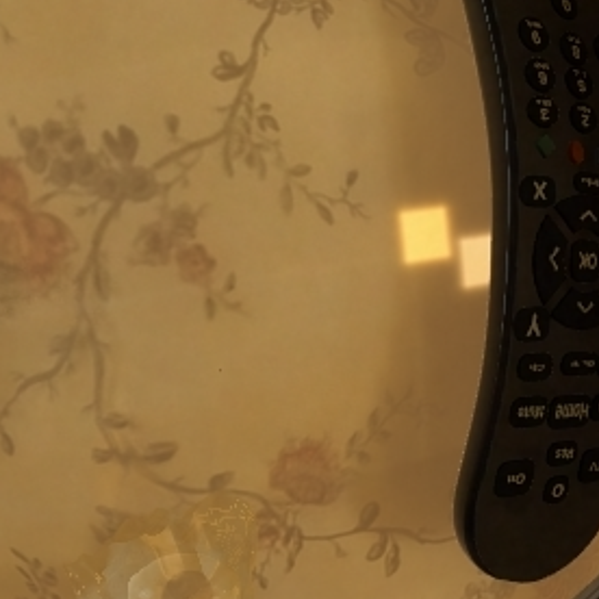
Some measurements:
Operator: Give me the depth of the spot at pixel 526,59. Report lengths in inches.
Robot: 4.9 in
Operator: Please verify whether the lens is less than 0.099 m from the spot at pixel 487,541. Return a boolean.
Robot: false
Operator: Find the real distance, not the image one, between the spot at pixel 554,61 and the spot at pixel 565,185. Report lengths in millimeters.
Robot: 31 mm
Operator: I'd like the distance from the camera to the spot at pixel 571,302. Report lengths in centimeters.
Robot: 13.0 cm
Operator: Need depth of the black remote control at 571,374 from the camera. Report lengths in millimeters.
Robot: 132 mm
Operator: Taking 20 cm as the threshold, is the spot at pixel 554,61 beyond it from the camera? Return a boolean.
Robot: false
